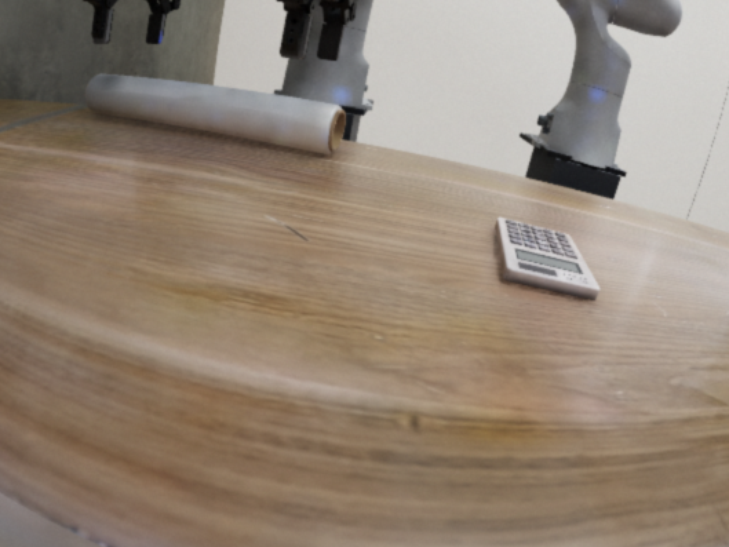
1. Give me the range from the camera to the spot at pixel (13, 357).
110 millimeters.
2. Give me the range from the camera to the plastic wrap roll at pixel (270, 117).
372 millimeters.
3. Give me the range from the camera to the calculator at pixel (517, 244).
245 millimeters.
4. Give me the range from the camera to the spot at pixel (273, 371).
135 millimeters.
5. Give me the range from the camera to the spot at pixel (178, 155).
326 millimeters.
